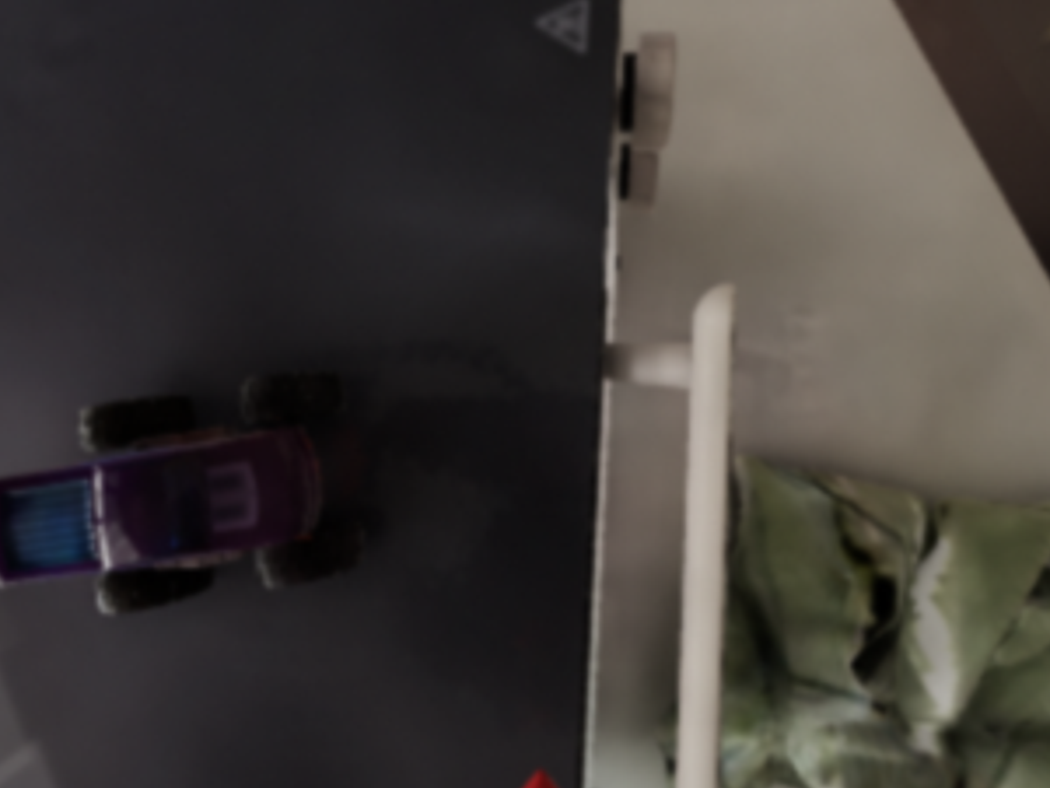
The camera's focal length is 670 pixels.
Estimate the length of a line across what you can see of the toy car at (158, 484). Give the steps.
Real span: about 5.2 cm
Edge pixels: (144, 395), (178, 602)
Span in pixels = sqrt((178 - 144)^2 + (602 - 395)^2) = 210 px
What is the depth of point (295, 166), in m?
0.199
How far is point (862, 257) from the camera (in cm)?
40.1
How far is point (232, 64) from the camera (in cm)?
20.2
